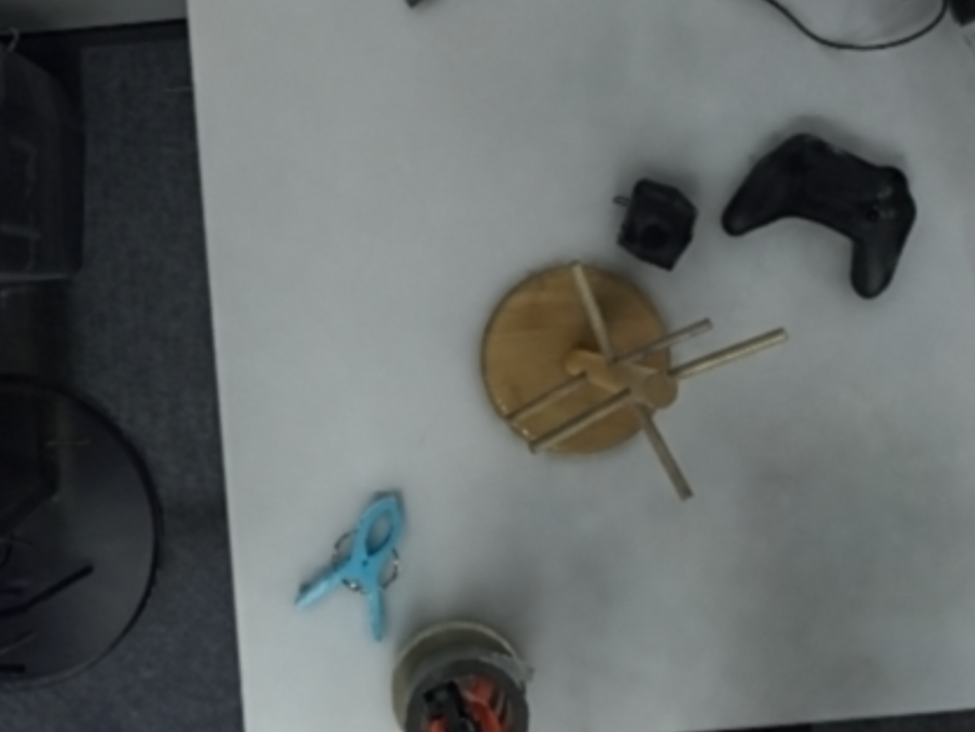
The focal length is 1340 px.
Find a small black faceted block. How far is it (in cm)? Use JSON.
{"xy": [653, 239], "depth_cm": 111.4}
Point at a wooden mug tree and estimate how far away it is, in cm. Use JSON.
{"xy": [574, 340], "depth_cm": 114.9}
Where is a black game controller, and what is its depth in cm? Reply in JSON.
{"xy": [807, 162], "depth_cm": 111.6}
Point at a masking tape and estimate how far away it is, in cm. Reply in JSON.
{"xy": [405, 660], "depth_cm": 114.0}
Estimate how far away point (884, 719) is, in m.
1.92
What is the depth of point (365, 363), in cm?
115.9
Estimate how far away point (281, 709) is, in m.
1.16
